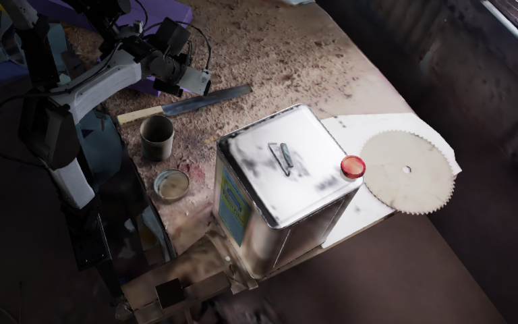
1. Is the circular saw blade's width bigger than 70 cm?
No.
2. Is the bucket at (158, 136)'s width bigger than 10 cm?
No.
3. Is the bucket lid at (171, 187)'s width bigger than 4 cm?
Yes.
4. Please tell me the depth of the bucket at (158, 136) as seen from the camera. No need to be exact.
131 cm.
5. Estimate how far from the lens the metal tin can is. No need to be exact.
87 cm.
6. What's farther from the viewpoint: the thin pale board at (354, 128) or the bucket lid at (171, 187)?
The thin pale board.
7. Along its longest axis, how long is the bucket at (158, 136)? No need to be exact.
13 cm.
